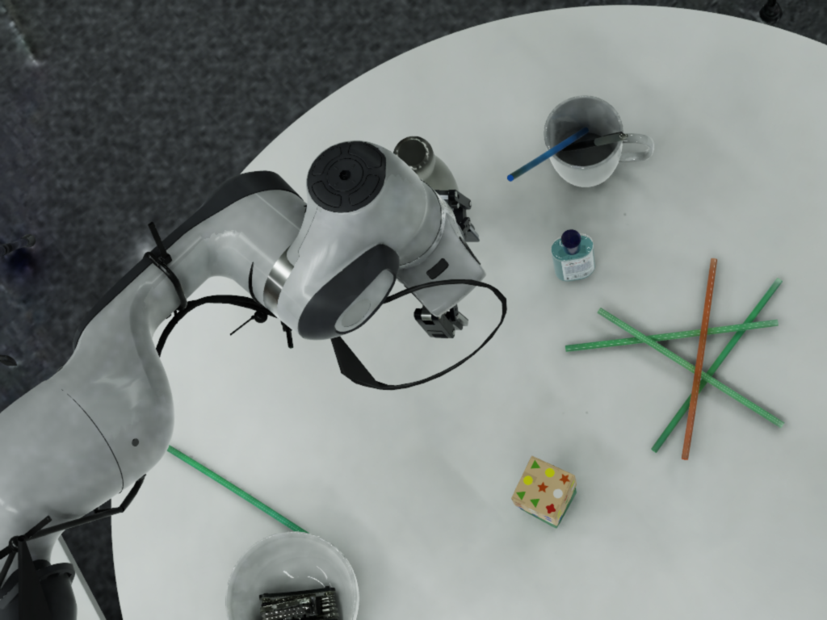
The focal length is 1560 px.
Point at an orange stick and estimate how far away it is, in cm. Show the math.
Position in the image: (713, 267)
Edges: (684, 460), (714, 258)
Span in the image = √((714 − 684)² + (460 − 258)²) = 204 px
Actual span ≈ 24.6 cm
Distance = focal length × actual span ÷ span in the image = 1560 × 24.6 ÷ 204 = 188.1 cm
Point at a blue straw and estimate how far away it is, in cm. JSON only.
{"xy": [563, 144], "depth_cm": 184.4}
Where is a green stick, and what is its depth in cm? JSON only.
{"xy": [245, 496], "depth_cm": 186.8}
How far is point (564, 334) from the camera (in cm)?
187.3
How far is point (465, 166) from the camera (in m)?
1.950
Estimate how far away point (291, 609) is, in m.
1.785
